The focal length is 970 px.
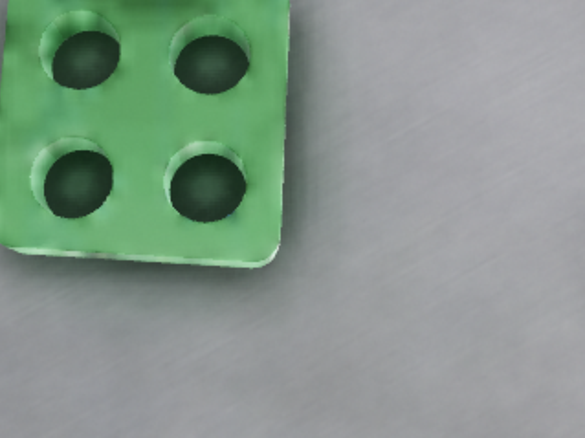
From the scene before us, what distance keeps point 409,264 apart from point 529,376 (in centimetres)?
2.5

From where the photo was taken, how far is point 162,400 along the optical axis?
148 mm

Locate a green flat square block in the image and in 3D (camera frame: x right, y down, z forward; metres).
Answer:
(147, 30), at (-0.022, -0.028, 0.146)

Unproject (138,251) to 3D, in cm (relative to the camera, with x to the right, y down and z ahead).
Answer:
(-2.2, 0.5, 14.1)

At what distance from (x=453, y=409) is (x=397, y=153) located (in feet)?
0.133

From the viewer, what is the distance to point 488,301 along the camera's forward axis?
15.2cm

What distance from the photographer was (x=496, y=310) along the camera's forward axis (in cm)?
15.2

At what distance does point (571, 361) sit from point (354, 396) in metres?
0.034

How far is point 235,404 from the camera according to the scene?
0.487 ft

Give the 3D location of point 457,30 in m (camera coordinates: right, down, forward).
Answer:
(0.026, -0.030, 0.158)

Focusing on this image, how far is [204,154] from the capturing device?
154 mm

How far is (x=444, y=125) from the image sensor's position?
156 mm

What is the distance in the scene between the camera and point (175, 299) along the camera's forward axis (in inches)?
5.91

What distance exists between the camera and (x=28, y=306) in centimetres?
14.9
